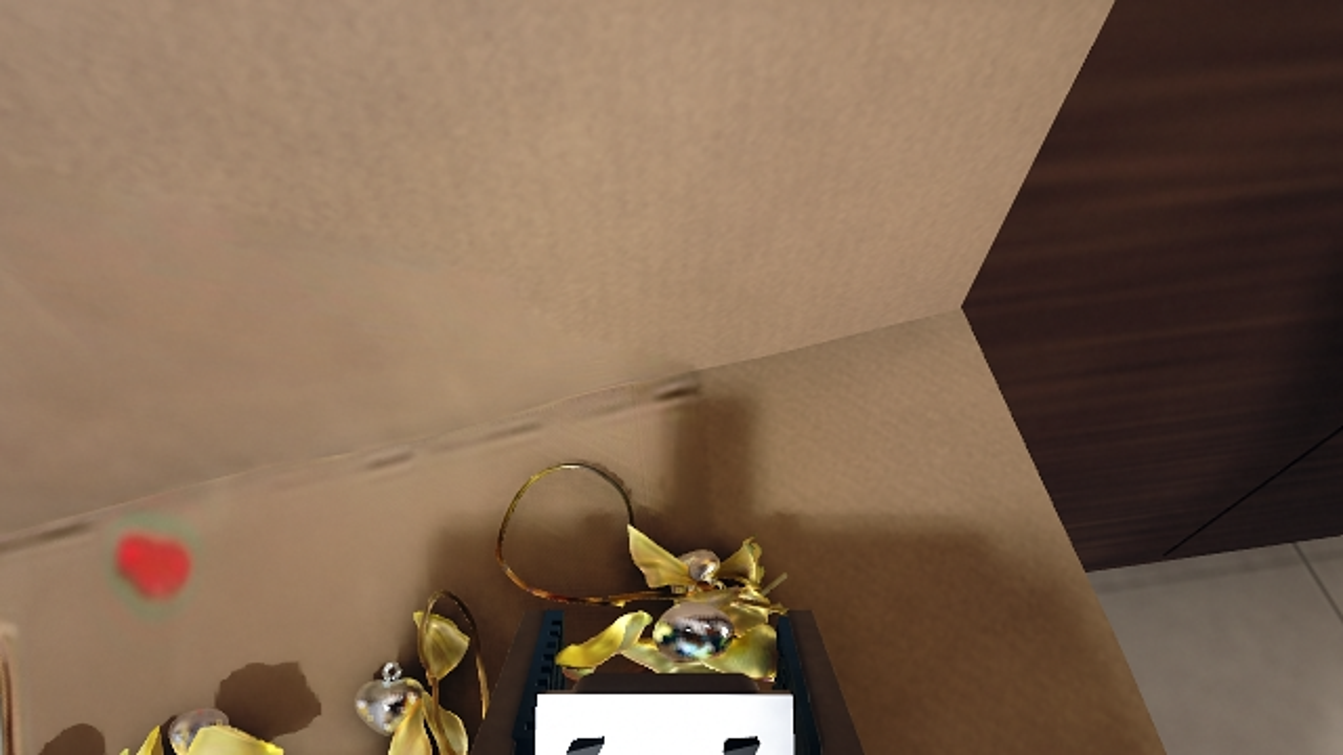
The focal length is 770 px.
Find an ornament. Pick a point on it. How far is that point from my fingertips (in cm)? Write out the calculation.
Where the fingertips would meet: pixel (668, 656), depth ~ 17.7 cm
Ornament: pixel (676, 646), depth ~ 16.3 cm
Ahead = object depth - fingertip depth = 16.3 - 17.7 = -1.4 cm
Right of the fingertips ~ 0.2 cm
Down from the fingertips ~ -0.7 cm
Distance = sqrt(ahead**2 + right**2 + down**2) = sqrt((-1.4)**2 + 0.2**2 + (-0.7)**2) = 1.6 cm
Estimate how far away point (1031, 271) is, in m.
0.441
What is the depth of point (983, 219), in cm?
25.9
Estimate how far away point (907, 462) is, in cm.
26.3
